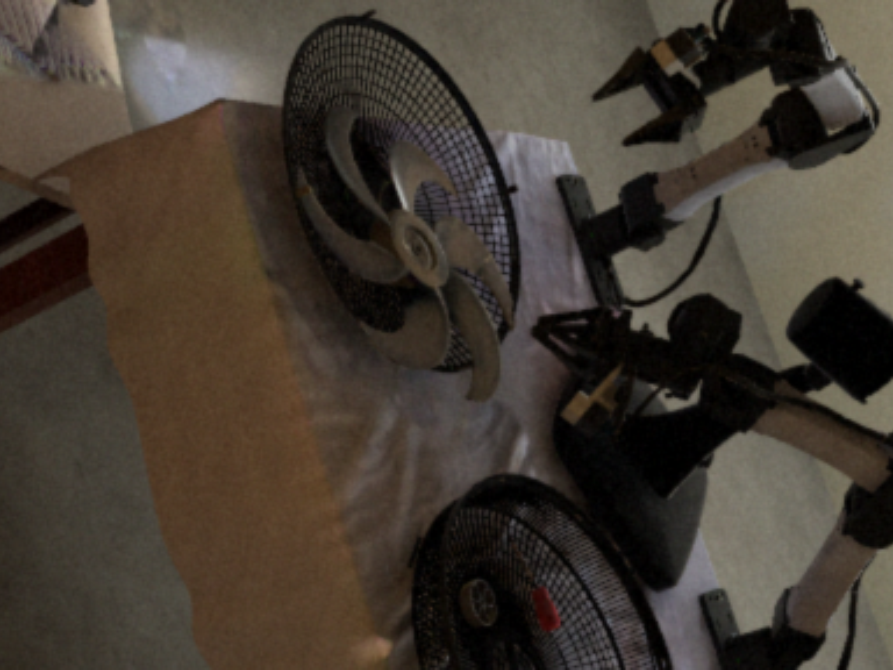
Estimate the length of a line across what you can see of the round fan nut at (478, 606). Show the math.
Physical size ≈ 5.0 cm
Endpoints: (473, 582), (482, 625)
Size in the image = √((482 − 473)² + (625 − 582)²) = 44 px
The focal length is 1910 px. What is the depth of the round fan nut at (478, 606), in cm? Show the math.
Distance from the camera = focal length × physical size / size in the image = 1910 × 5.0 / 44 = 217.0 cm
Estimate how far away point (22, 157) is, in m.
2.33
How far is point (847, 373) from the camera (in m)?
2.33
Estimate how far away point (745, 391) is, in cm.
226.2
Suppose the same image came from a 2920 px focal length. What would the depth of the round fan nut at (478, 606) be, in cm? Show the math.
Distance from the camera = focal length × physical size / size in the image = 2920 × 5.0 / 44 = 331.8 cm
